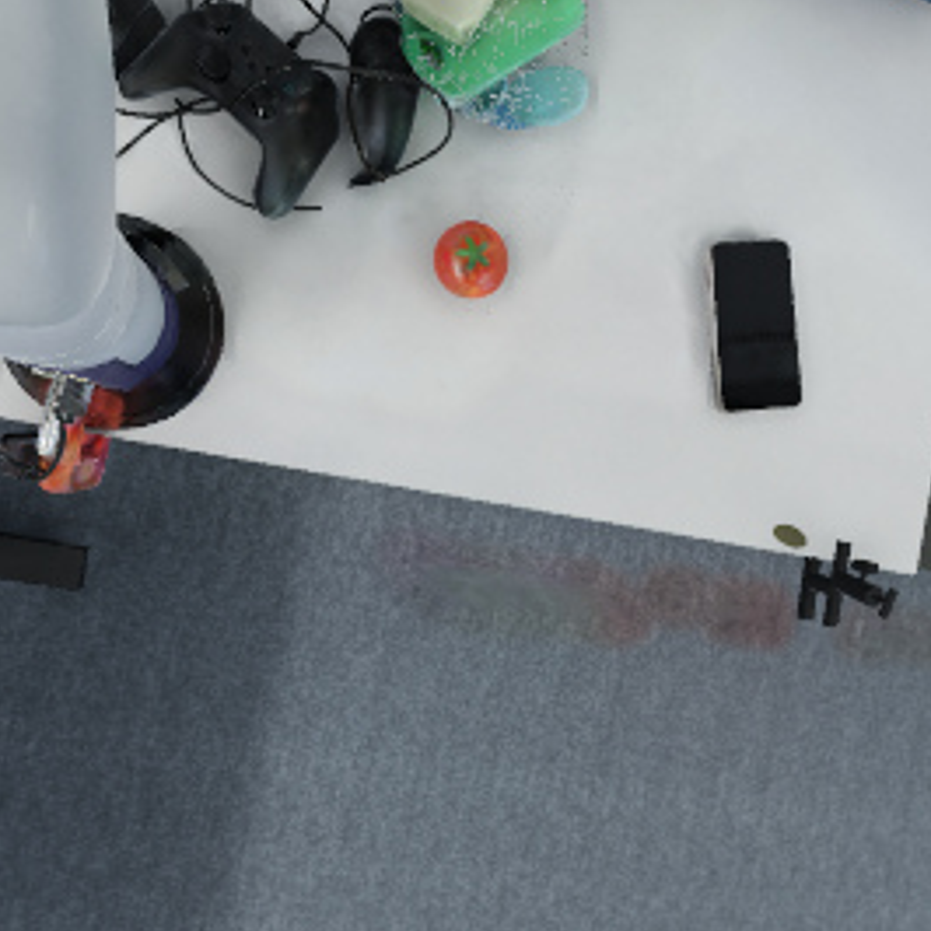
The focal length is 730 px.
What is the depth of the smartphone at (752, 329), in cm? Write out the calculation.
Physical span ~ 15.1 cm
Opposite edges: (746, 241), (759, 412)
Apparent span = sqrt((759 - 746)**2 + (412 - 241)**2) = 171 px
Depth = focal length * physical span / apparent span = 730 * 15.1 / 171 = 64.5 cm
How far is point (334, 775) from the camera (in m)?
1.329
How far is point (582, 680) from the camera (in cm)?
141.8
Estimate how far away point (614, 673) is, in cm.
143.1
